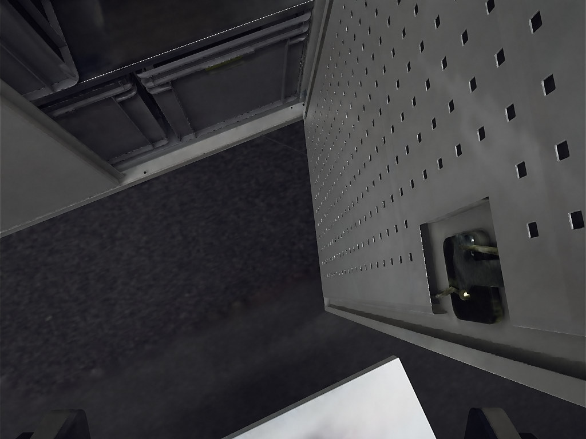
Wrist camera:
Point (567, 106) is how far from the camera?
22.6 cm
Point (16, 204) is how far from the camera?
114.6 cm
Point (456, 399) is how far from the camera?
132.9 cm
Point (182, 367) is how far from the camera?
129.7 cm
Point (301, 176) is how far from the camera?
141.2 cm
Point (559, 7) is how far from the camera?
22.5 cm
